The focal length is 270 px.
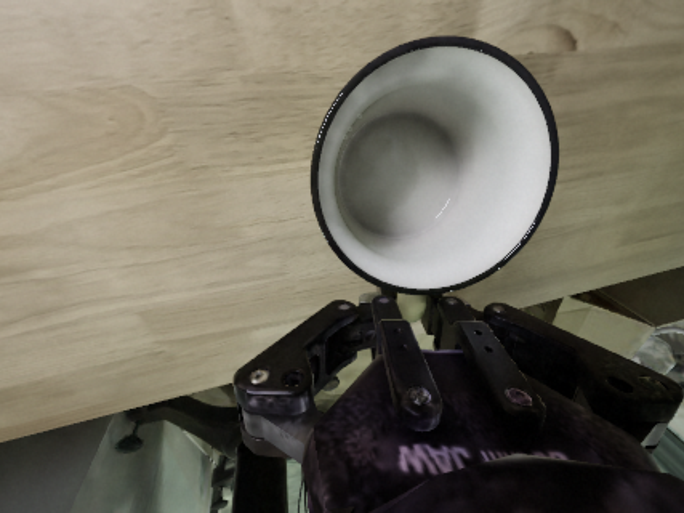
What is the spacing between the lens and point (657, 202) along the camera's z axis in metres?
0.30

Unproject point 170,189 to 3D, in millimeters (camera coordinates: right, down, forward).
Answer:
(-112, -43, 179)

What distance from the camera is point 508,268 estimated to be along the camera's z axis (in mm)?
299

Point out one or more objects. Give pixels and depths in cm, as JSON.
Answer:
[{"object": "white cup", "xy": [393, 145], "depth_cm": 17.0}]

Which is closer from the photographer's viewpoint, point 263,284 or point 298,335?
point 298,335

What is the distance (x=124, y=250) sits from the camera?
0.638 ft

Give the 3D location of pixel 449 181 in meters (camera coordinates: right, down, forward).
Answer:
(0.071, -0.049, 0.176)

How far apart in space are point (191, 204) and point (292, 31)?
122mm

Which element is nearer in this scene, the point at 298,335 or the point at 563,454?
the point at 563,454

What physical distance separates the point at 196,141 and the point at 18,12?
0.08 m

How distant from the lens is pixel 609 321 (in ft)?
3.45

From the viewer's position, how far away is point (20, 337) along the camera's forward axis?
21.3 centimetres

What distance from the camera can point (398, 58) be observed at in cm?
9.3

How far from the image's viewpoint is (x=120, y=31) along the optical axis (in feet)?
0.45

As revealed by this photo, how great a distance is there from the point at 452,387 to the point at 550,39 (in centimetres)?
23.8

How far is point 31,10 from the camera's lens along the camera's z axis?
4.98 inches

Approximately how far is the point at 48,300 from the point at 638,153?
0.52 metres

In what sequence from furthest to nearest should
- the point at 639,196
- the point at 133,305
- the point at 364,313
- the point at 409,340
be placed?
the point at 639,196, the point at 133,305, the point at 364,313, the point at 409,340
